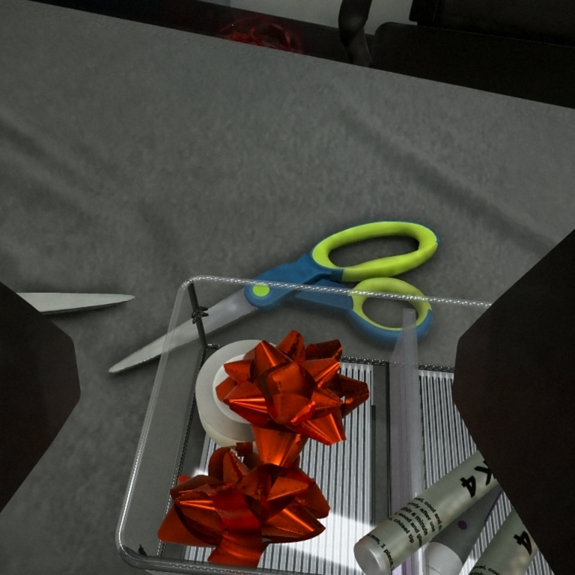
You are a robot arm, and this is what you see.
- To line the hand up with the red bow decoration at [301, 400], how far left or right, and how far up or down?
[A] 1 centimeter to the right, then 8 centimeters up [B] 1 centimeter to the right, then 8 centimeters down
- [B]
- I want to touch the marker at [385, 537]. How should I move, in my own frame?
[A] 4 centimeters to the right, then 10 centimeters down, then 6 centimeters forward [B] 4 centimeters to the left, then 10 centimeters down, then 6 centimeters forward [C] 4 centimeters to the left, then 10 centimeters up, then 6 centimeters forward [D] 4 centimeters to the right, then 10 centimeters up, then 6 centimeters forward
- [A]
- what is distance of the red bow decoration at [301, 400] to the camera
[A] 6 centimeters [B] 24 centimeters [C] 12 centimeters
- [B]
- The blue-green scissors at [311, 271] sits on which side of the fingers, left or right?
[A] right [B] left
- [A]
- Should the hand be moved left or right to match up with the spot at [99, 203]?
[A] right [B] left
- [B]
- In the left-right direction, how far is the spot at [50, 290] from the fingers?
[A] 13 centimeters to the right [B] 13 centimeters to the left
- [B]
- Could you tell me how far to the left or right the spot at [522, 246] is from the fingers?
[A] 15 centimeters to the left [B] 15 centimeters to the right
- [B]
- How far must the end effector move forward until its tips are level with the blue-green scissors at [311, 271]?
[A] 46 centimeters [B] 65 centimeters [C] 23 centimeters [D] 32 centimeters
- [C]
